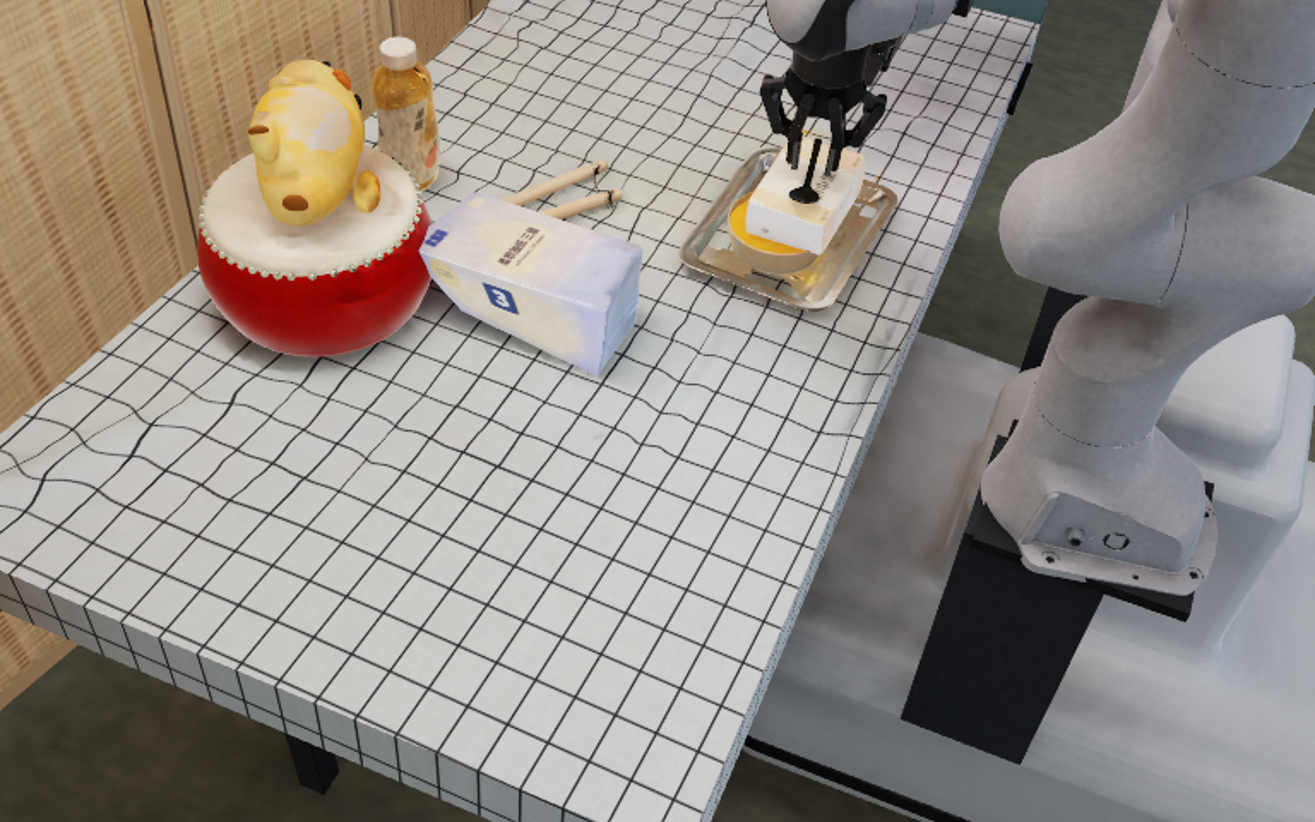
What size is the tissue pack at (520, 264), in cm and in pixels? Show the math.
Real size ≈ 23.6 cm
Endpoints: (433, 223), (636, 319)
Size in the image = √((636 - 433)² + (319 - 223)²) = 225 px
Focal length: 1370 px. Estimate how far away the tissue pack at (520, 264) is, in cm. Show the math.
Distance from the camera = focal length × real size / size in the image = 1370 × 23.6 / 225 = 143.7 cm
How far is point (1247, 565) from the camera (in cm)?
149.1
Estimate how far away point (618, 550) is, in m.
1.277
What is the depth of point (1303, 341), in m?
2.589
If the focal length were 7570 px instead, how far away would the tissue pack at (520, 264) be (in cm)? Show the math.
Distance from the camera = focal length × real size / size in the image = 7570 × 23.6 / 225 = 794.0 cm
